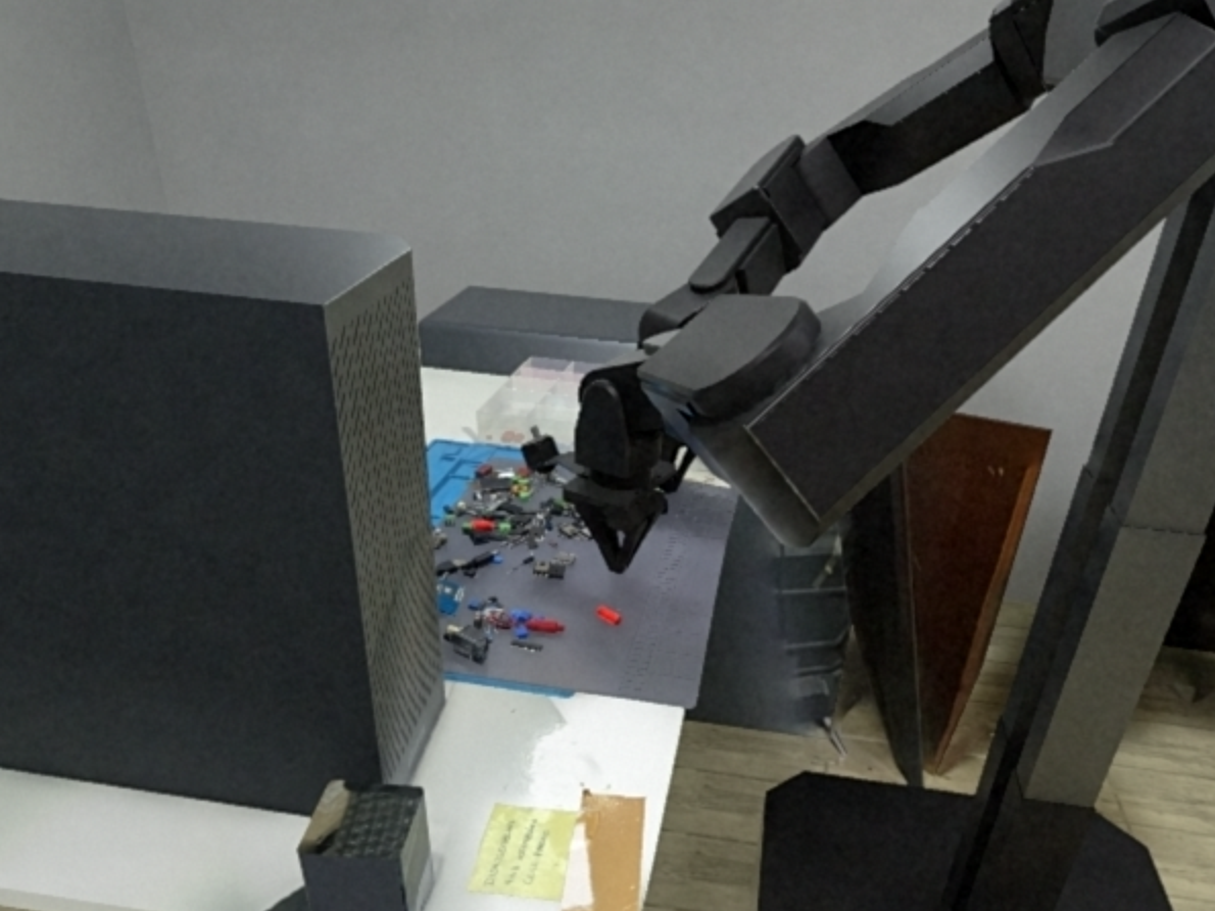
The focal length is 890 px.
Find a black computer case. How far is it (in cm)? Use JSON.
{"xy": [72, 572], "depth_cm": 53.6}
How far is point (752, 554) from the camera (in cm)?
172.6
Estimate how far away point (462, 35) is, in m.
1.944
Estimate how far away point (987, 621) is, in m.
1.683
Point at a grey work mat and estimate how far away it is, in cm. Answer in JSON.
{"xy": [681, 574], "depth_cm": 90.2}
